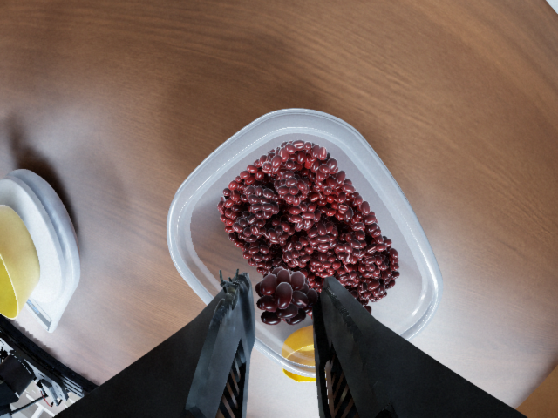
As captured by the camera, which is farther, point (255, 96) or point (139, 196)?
point (139, 196)

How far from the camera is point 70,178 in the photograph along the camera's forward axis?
0.197 m

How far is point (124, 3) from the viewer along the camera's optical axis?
0.150 metres

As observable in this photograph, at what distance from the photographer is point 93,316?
0.247 metres

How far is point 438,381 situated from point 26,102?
1.159 feet

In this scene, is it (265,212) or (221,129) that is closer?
(265,212)

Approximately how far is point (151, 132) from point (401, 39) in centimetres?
20.4

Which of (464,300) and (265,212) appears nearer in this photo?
(265,212)

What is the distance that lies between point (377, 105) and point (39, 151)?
0.315 metres

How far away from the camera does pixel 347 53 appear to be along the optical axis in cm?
16.3

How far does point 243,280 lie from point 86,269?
24.9 centimetres

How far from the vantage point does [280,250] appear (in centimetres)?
18.6

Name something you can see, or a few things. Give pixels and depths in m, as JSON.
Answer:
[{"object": "white scale", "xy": [45, 202], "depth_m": 0.178}]

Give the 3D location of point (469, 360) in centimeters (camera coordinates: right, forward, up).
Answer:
(25.9, 25.5, -20.7)

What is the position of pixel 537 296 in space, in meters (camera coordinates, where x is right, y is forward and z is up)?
(0.350, 0.225, -0.119)

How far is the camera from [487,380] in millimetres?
275

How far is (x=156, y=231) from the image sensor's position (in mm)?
208

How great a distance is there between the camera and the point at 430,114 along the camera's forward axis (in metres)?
0.173
